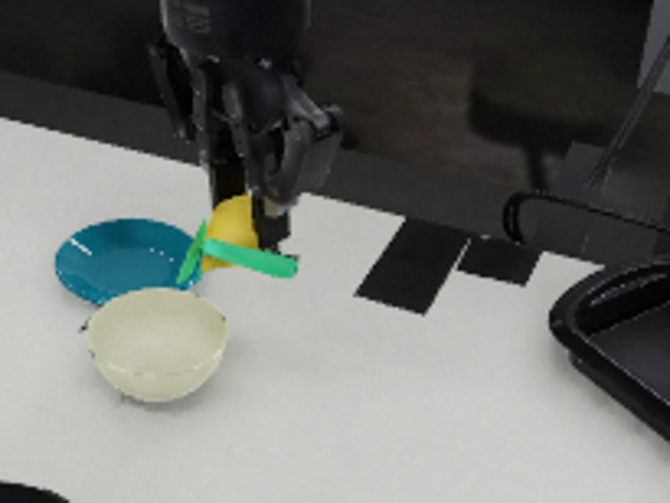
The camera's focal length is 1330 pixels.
Operator: What distance is the small bowl at column 161, row 338 from the camera at (metres)? Answer in JSON.
Robot: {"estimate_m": 0.811}
Operator: The yellow toy at column 227, row 230 is how far from the camera (metres)? Answer in JSON.
Robot: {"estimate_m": 0.721}
Operator: Compare the spot at pixel column 459, row 129 with the spot at pixel column 465, row 272: which one is closer to the camera? Answer in JSON.
Robot: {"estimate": "spot at pixel column 465, row 272"}
Operator: Report the depth value at the spot at pixel column 4, row 292. I need it in metres. Answer in JSON.
Robot: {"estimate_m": 0.857}
Operator: From where this photo was taken, how far away is the spot at pixel column 397, row 115 (metres)? Answer in JSON.
Robot: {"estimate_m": 2.691}
Operator: how far is the small bowl at column 161, row 338 from the spot at pixel column 459, row 129 in real life
I need it in metres. Answer in JSON.
Robot: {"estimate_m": 1.906}
Operator: What's the distance from my viewpoint to the spot at pixel column 495, row 227 (metres)? Answer in JSON.
Robot: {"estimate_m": 2.369}
Operator: Estimate depth: the spot at pixel column 449, row 338. I need it in metres. Answer in JSON.
Robot: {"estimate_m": 0.844}
